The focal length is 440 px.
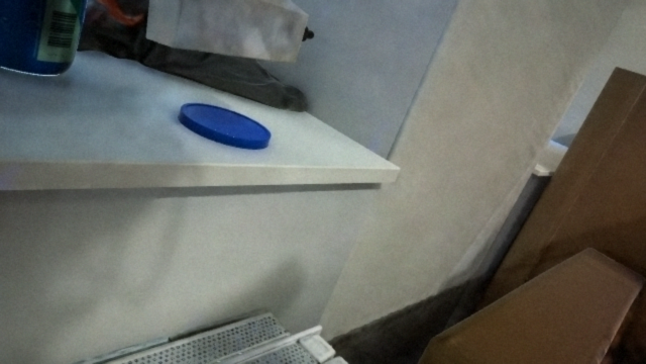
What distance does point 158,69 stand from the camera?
475 mm

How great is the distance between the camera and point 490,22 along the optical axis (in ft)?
1.627

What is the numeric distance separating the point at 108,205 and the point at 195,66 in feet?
0.876

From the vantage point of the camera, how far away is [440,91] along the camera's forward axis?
495 mm

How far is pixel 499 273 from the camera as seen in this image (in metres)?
1.010

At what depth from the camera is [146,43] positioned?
1.551 feet

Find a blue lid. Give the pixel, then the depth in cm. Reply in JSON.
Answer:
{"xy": [231, 123], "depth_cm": 37.8}

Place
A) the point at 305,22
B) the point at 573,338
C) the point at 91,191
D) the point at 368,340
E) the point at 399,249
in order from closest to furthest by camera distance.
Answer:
the point at 91,191, the point at 305,22, the point at 573,338, the point at 399,249, the point at 368,340

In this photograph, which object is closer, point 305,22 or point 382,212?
point 305,22

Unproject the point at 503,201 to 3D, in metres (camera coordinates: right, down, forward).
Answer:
(0.352, 0.038, 0.866)

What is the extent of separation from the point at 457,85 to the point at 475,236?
0.424 metres

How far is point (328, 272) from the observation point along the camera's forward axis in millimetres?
522

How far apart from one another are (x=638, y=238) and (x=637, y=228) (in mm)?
19

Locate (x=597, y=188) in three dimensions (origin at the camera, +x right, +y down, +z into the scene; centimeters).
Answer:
(54.8, 1.3, 88.8)

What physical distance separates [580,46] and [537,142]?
0.589 ft

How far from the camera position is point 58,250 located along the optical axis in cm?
27.2

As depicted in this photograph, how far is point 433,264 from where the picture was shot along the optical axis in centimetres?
76.4

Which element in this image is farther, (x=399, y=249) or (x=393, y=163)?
(x=399, y=249)
